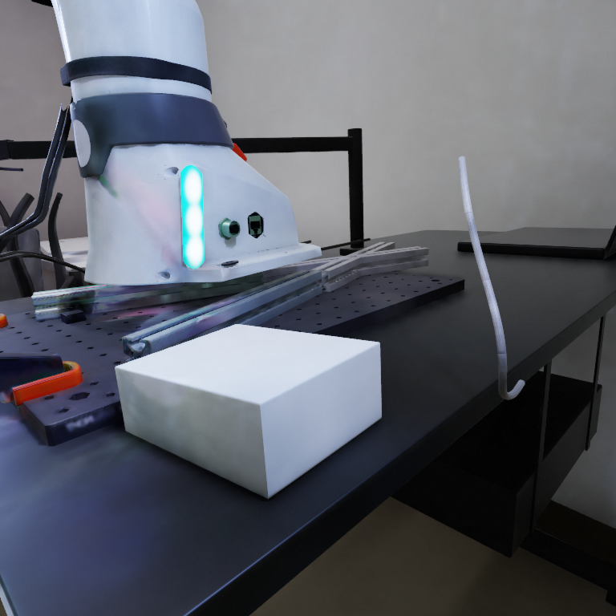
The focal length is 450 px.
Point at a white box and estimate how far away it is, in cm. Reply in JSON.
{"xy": [248, 379], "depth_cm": 19.8}
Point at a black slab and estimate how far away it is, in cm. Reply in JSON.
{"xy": [534, 237], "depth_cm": 85.8}
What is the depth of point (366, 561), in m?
1.201
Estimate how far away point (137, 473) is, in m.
0.206
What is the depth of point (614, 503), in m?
1.128
